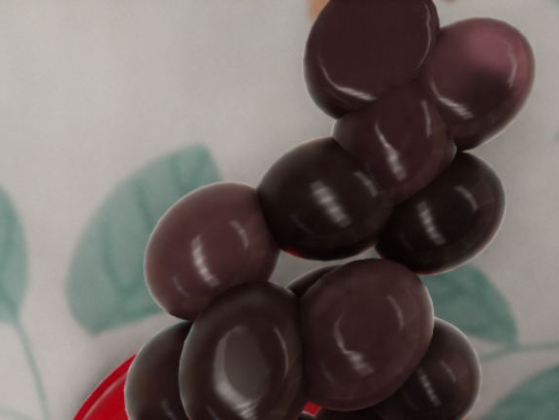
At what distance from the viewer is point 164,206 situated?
189mm

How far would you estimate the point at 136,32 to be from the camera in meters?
0.18

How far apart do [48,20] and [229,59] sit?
3.8 cm

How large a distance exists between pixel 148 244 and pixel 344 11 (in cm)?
4.7

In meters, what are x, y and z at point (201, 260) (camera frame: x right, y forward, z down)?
(-0.012, 0.135, 0.008)

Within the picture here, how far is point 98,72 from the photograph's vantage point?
0.607 ft

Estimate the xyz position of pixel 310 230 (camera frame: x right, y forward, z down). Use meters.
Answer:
(0.005, 0.135, 0.003)

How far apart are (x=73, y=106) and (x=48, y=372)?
0.06 metres

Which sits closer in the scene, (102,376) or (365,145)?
(365,145)

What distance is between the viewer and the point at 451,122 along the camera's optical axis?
134 mm

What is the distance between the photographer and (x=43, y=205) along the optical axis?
0.19 m

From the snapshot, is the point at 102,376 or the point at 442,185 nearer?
the point at 442,185

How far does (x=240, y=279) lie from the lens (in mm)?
137

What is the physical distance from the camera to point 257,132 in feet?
0.61

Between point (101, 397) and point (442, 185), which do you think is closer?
point (442, 185)

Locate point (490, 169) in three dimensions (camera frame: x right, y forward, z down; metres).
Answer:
(0.033, 0.140, -0.006)

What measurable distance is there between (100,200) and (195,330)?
6.5 cm

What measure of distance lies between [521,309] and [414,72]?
0.259 ft

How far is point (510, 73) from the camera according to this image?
134 millimetres

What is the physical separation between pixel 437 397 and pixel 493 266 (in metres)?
0.07

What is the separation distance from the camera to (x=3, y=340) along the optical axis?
0.628 feet
